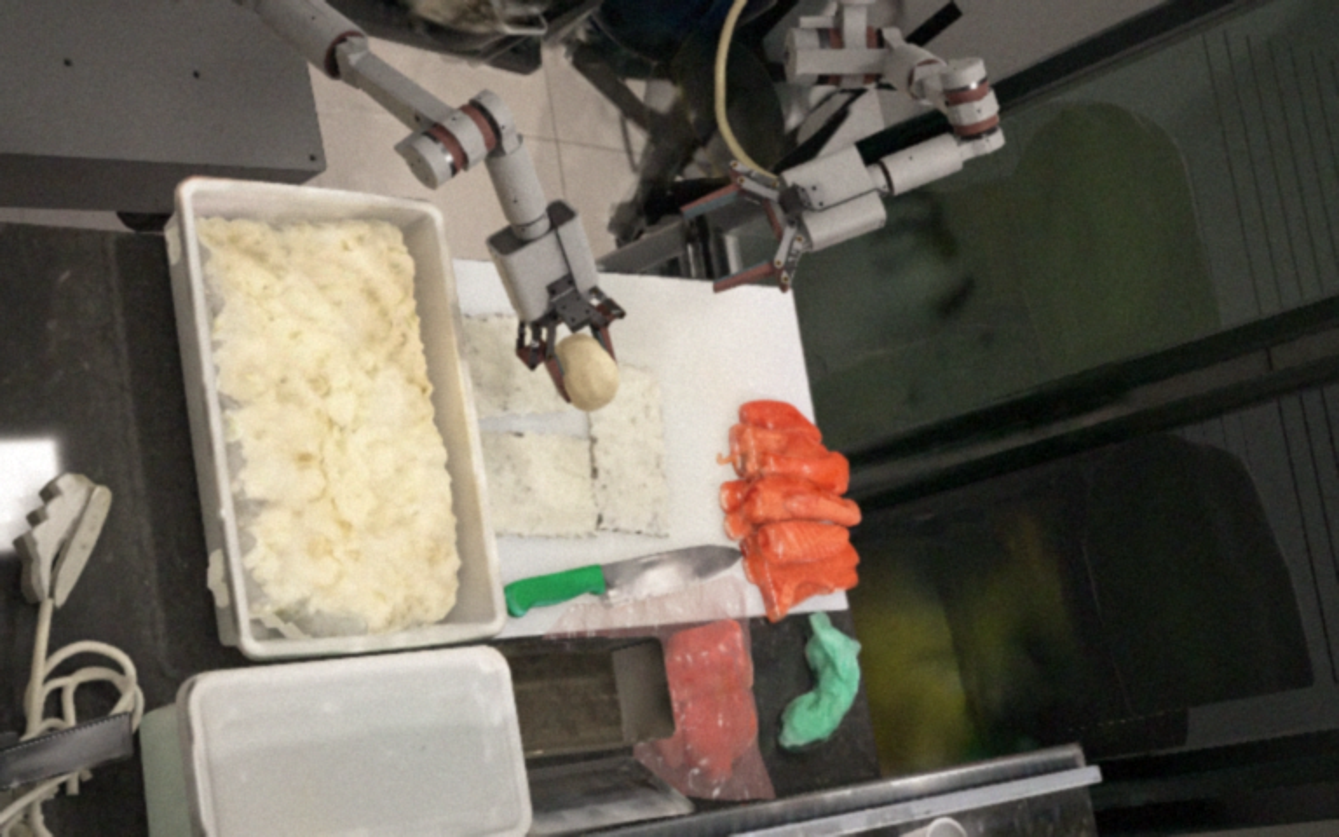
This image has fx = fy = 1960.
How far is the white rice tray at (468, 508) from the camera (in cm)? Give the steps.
Actual size ≈ 44.1 cm
Edges: (302, 186), (366, 651)
Size in the image = √((366 − 302)² + (651 − 186)²) = 469 px
Depth = focal length × actual size / size in the image = 1960 × 44.1 / 469 = 184.3 cm
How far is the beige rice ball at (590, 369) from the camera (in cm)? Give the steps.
Actual size ≈ 5.3 cm
Edges: (563, 377), (615, 363)
Size in the image = √((615 − 563)² + (377 − 363)²) = 54 px
Depth = focal length × actual size / size in the image = 1960 × 5.3 / 54 = 192.4 cm
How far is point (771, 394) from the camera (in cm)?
232.8
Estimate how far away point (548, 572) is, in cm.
201.8
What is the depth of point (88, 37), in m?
2.52
